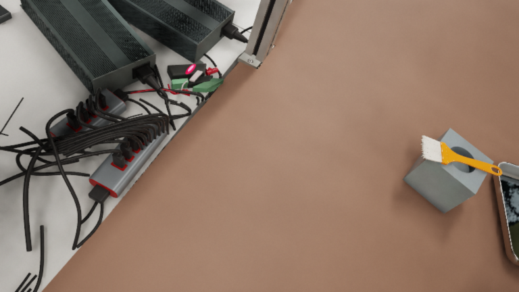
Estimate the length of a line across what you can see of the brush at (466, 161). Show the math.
True size ~ 14.3 cm
Endpoints: (422, 146), (501, 174)
Size in pixels = sqrt((501 - 422)**2 + (174 - 146)**2) = 84 px
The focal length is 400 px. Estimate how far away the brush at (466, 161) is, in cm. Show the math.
Distance from the camera = focal length * true size / size in pixels = 400 * 14.3 / 84 = 68.1 cm
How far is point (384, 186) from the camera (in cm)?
68.9
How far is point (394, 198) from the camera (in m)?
0.680
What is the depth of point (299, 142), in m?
0.694
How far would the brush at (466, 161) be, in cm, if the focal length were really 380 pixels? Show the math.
Distance from the camera = focal length * true size / size in pixels = 380 * 14.3 / 84 = 64.7 cm
